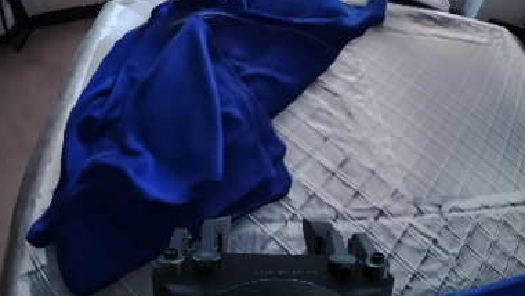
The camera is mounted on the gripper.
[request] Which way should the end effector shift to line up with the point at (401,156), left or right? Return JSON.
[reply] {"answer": "right"}
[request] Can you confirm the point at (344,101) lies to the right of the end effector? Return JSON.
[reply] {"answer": true}
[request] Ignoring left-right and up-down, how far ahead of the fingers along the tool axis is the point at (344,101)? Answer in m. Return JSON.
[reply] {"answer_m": 0.218}
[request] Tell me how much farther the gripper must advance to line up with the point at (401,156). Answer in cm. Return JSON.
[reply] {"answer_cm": 16.6}
